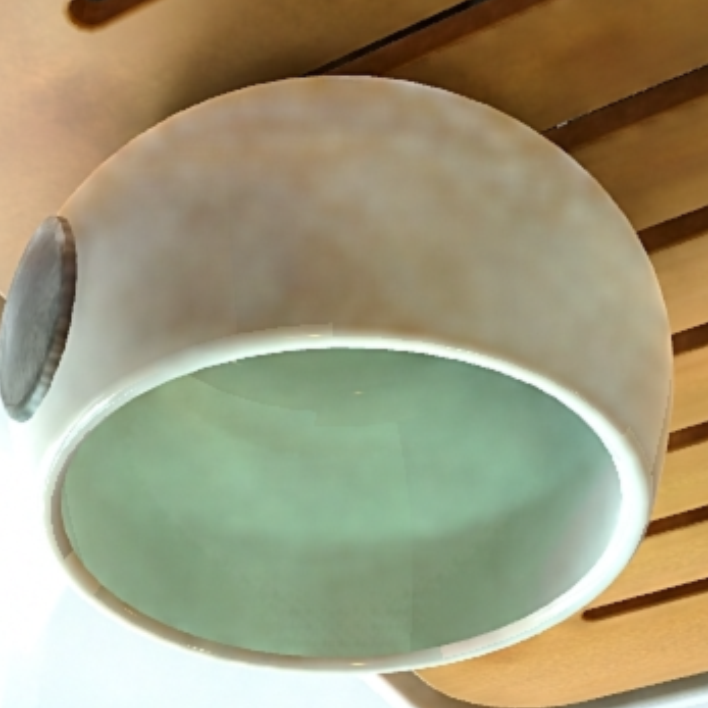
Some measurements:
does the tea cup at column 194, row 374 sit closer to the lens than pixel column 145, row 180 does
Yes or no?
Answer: No
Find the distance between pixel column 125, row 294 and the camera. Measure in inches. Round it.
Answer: I'd estimate 5 inches.
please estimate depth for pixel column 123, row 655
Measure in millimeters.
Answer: 282 millimeters, roughly.
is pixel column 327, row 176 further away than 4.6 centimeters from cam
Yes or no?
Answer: Yes
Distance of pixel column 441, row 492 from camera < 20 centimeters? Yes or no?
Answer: Yes
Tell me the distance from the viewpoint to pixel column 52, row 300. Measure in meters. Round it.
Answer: The camera is 0.12 meters from pixel column 52, row 300.
